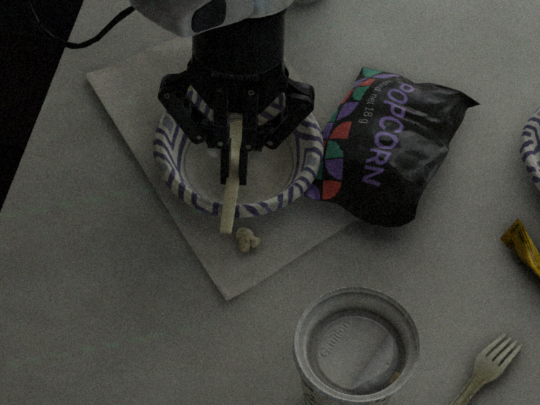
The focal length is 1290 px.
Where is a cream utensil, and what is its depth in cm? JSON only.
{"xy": [481, 371], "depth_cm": 106.1}
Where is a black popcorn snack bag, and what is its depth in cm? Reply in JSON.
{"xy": [414, 125], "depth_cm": 116.1}
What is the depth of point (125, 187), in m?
1.166
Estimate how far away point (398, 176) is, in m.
1.113
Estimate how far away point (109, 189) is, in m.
1.164
